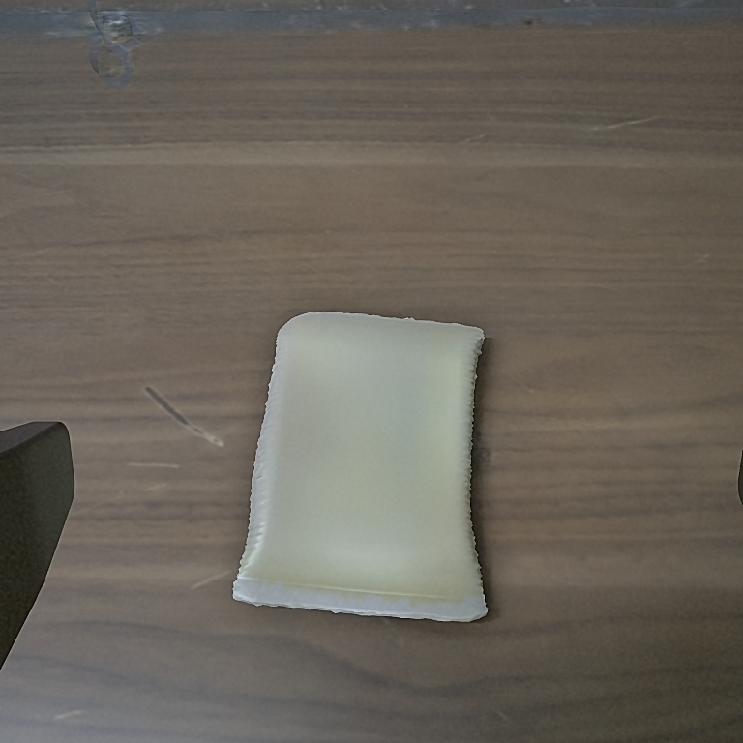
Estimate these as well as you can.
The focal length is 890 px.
[request] how far sideways is the surface at (227,288) from the tool tip
(in centimeters) No need to be exact.
[reply] From here, 6 cm to the left.
[request] Please estimate the fingertips' distance from the cream sponge. (in centimeters) No need to be exact.
[reply] 19 cm away.
[request] From the wrist camera's point of view, how high or low is the surface at (375,705) relative to the gripper's aim, in centimeters? No need to be exact.
[reply] 14 cm down in the wrist view.
[request] What lateral correction lines the TCP up with the surface at (670,421), in centimeters? No need to be exact.
[reply] That's 10 cm to the right.
